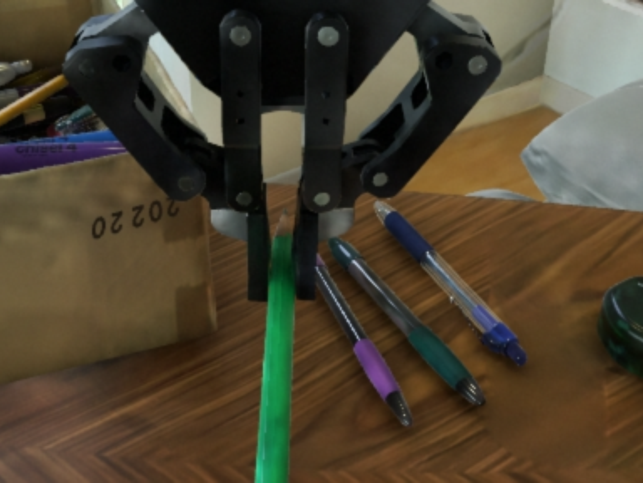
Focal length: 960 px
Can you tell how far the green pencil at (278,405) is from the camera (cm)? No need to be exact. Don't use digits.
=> Twenty-eight centimetres
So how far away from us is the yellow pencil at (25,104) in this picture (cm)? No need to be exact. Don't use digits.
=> Fifty-one centimetres
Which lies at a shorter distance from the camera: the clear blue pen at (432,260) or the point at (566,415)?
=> The point at (566,415)
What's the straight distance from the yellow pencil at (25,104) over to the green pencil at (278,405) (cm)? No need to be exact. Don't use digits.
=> Twenty-nine centimetres
